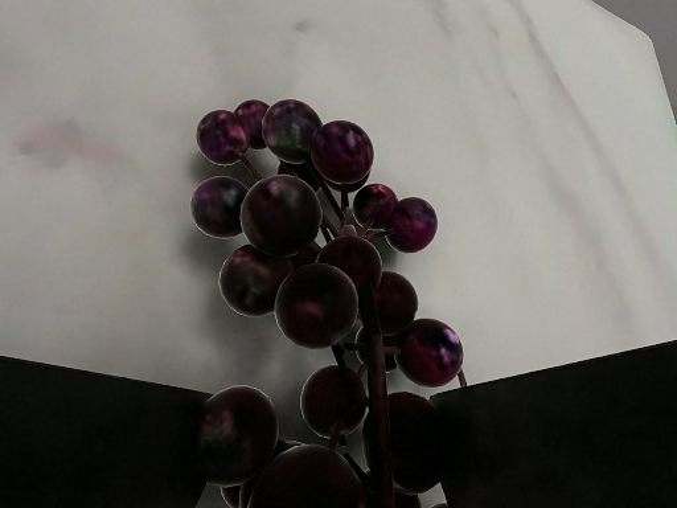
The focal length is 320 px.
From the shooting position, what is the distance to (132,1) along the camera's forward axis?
12.2 centimetres

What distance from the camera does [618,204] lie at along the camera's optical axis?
0.189 m

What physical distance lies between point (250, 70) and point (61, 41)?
2.39 inches

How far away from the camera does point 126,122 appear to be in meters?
0.105

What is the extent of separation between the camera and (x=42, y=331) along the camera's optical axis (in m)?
0.079

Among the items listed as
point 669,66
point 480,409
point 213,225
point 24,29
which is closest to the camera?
point 480,409

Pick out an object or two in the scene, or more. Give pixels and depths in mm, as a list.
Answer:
- dark red grapes (413, 446): 59 mm

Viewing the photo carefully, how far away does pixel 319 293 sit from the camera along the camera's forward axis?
0.056m

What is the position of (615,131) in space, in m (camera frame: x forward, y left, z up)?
(0.221, -0.189, 0.084)

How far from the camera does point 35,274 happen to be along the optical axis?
8.2 cm

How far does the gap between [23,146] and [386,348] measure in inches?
4.54

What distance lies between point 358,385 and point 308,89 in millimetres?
120

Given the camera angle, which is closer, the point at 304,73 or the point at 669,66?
the point at 304,73

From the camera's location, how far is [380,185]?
0.339ft

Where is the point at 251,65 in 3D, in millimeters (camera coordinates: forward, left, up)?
(131, 35, 76)

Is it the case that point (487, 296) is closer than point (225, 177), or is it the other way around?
point (225, 177)

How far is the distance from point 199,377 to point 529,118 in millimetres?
213

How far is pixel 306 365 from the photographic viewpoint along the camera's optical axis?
97 millimetres
